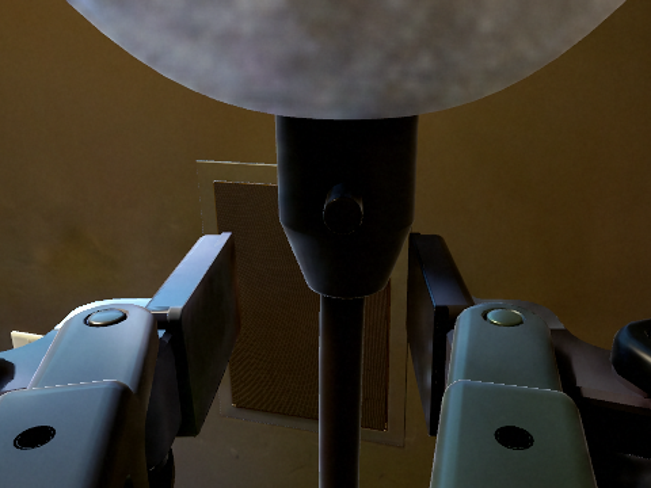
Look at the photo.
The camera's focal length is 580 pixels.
- camera distance the point at (111, 98) minus the point at (167, 8): 58.8 centimeters.
- the point at (183, 179)–the point at (290, 26) distance: 62.4 centimeters.
- the point at (148, 145) to the point at (54, 282) dist: 26.5 centimeters.
- farther item, the point at (183, 179) vs the point at (290, 26): The point at (183, 179).
- d(the point at (111, 98), the point at (167, 8)): 64.1 centimeters.
- nearer of the point at (296, 111) and the point at (148, 145): The point at (296, 111).
- depth of the point at (54, 282): 83.1 centimeters.
